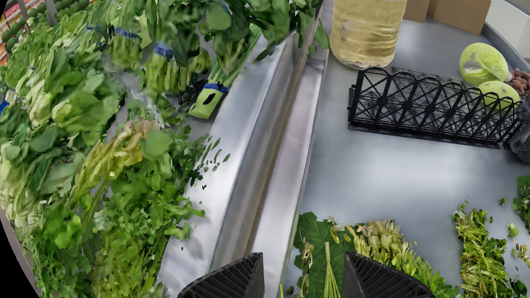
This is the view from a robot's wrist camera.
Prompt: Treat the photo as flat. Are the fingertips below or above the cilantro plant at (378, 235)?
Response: In the photo, the fingertips are below the cilantro plant at (378, 235).

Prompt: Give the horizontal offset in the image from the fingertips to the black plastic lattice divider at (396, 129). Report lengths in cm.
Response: It's 17 cm right.

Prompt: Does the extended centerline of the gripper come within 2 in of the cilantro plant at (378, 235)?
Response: no

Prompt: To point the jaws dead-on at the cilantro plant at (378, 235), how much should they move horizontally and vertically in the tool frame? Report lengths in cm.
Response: You'd move 10 cm right and 6 cm down.

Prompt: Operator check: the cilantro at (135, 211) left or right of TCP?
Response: It's left for the cilantro at (135, 211).

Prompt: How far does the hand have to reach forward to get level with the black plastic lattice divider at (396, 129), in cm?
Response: About 27 cm along the axis.

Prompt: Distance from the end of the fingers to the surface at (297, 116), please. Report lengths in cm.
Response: Roughly 23 cm.

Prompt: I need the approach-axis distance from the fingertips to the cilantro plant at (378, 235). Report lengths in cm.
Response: 14 cm ahead.

